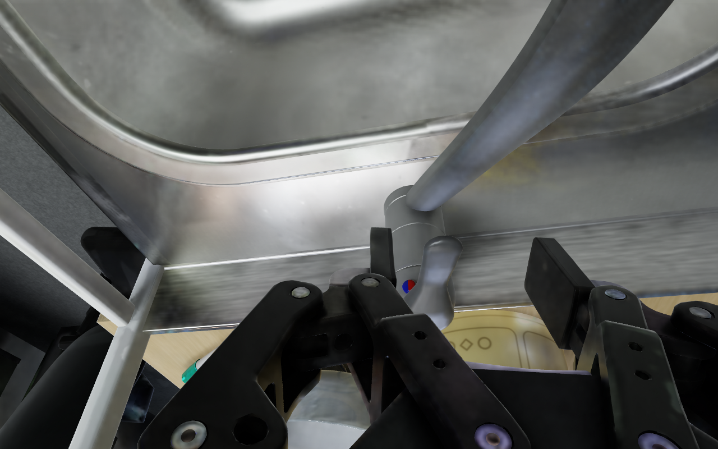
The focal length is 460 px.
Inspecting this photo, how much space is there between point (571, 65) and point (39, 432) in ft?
3.586

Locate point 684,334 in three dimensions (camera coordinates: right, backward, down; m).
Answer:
(0.082, -0.117, 0.028)

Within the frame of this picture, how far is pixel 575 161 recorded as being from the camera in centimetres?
31.8

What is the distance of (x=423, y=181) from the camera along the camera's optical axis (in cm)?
26.6

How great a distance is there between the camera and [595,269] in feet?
1.118

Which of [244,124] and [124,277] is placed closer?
[244,124]

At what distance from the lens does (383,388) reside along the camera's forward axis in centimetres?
10.2

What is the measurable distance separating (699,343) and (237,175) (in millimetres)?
289

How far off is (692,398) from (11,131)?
189.9cm

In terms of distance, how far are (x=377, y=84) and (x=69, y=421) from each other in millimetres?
921

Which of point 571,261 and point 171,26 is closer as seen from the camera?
point 571,261

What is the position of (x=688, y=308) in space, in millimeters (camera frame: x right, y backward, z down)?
(83, -117, 21)

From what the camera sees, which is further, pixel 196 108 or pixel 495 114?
pixel 196 108

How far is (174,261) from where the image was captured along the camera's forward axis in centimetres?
43.1

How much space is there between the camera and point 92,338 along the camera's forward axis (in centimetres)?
106.8

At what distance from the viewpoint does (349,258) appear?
39.9 centimetres

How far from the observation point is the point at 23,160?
1.625 m
